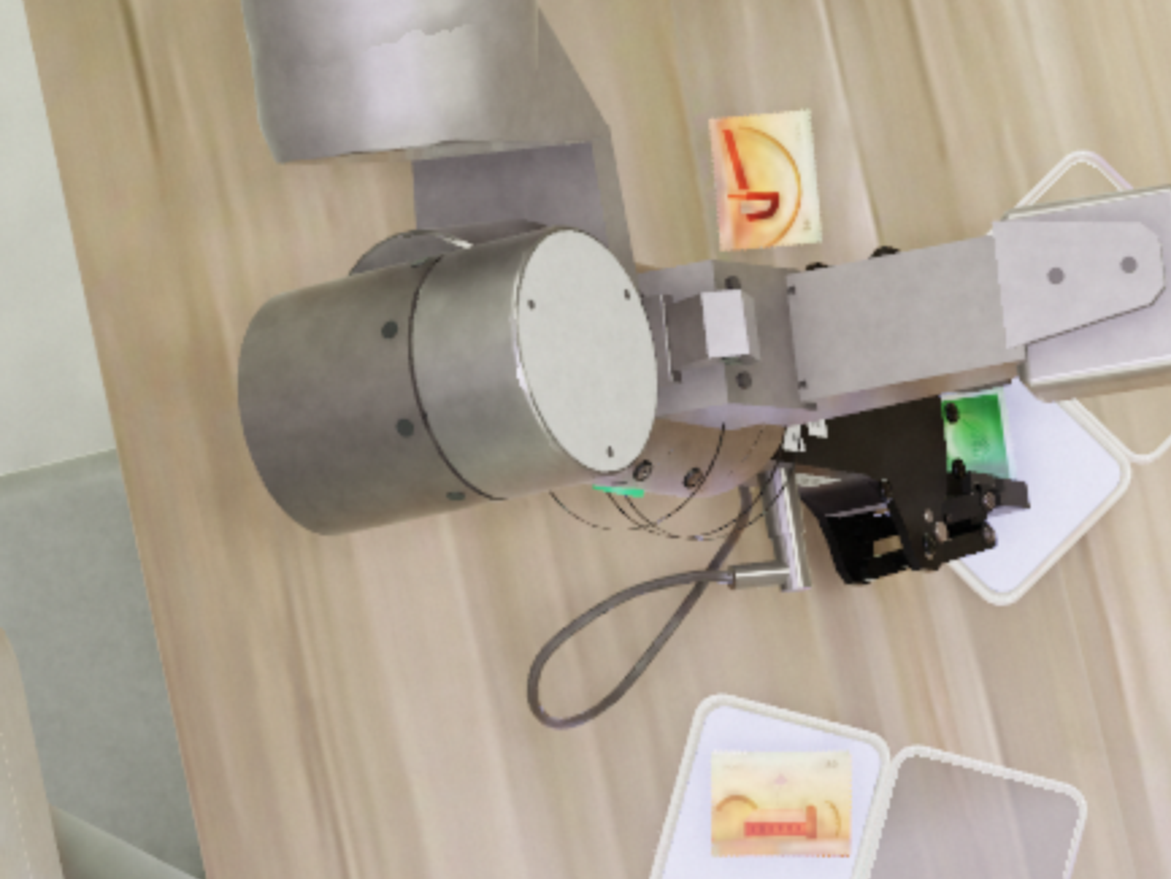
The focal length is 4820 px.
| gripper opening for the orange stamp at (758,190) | 0.1 ft |
